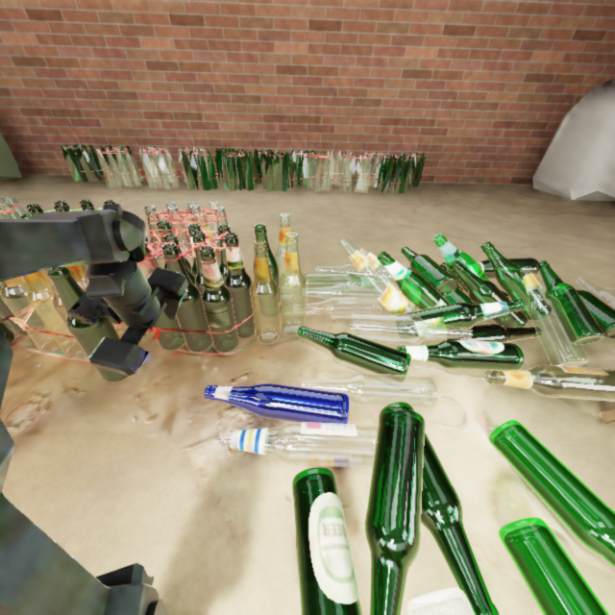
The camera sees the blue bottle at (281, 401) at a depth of 0.47 metres.
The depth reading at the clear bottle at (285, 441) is 0.41 metres.
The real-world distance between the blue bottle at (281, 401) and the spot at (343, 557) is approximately 0.22 metres.
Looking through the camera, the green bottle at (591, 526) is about 0.34 metres away.
